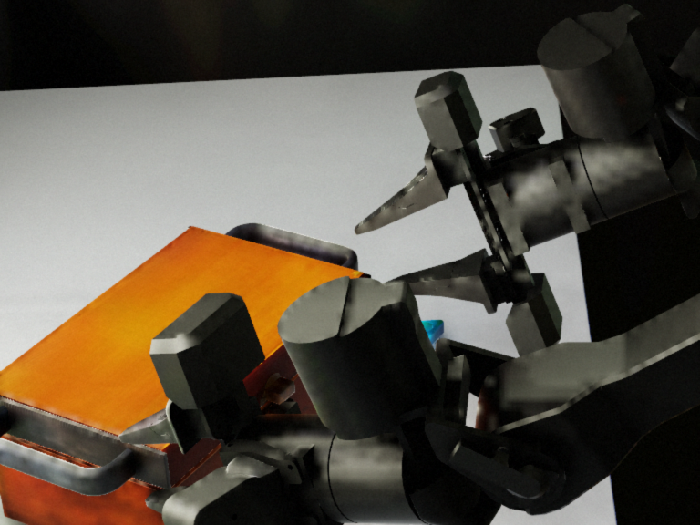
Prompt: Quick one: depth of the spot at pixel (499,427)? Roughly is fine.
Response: Approx. 102 centimeters.

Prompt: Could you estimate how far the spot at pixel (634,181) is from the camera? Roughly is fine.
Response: Approx. 131 centimeters.

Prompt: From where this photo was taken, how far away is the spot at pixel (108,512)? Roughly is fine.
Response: Approx. 125 centimeters.

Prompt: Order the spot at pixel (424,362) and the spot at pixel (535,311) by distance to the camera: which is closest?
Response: The spot at pixel (424,362).

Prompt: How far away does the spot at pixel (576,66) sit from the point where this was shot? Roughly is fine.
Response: Approx. 126 centimeters.

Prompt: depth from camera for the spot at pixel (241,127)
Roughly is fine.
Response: Approx. 175 centimeters.

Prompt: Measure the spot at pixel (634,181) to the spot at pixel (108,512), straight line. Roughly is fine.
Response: Approx. 38 centimeters.

